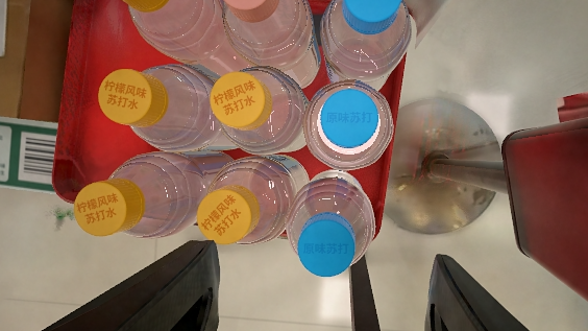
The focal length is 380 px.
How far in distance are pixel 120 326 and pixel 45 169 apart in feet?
1.589

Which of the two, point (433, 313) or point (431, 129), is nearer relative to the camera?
point (433, 313)

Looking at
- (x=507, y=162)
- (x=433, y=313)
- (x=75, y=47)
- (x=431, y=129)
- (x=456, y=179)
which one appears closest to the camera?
(x=433, y=313)

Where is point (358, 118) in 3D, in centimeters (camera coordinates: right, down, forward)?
(3.3, -2.4, 19.0)

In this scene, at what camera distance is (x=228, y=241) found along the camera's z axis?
0.208 metres

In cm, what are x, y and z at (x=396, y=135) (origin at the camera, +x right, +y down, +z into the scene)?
(28.4, -8.4, 102.2)

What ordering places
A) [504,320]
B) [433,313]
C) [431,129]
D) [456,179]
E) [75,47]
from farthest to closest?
[431,129], [456,179], [75,47], [433,313], [504,320]

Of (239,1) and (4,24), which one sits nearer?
(239,1)

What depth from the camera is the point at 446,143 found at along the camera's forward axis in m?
0.995

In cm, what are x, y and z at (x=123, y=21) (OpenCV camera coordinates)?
(-18.1, -15.4, 41.7)

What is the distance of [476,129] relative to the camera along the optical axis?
0.996m

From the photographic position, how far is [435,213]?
3.335 feet

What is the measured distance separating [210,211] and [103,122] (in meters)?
0.278

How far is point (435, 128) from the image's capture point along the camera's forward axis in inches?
39.43

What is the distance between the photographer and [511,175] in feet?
1.157

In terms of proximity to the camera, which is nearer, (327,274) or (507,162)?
(327,274)

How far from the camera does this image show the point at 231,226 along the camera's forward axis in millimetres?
207

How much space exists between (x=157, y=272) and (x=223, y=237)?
124mm

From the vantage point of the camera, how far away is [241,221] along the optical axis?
8.12 inches

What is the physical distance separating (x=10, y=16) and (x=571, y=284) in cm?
53.0

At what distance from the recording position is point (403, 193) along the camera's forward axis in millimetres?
1022

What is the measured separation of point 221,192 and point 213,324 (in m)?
0.112

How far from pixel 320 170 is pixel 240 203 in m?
0.201
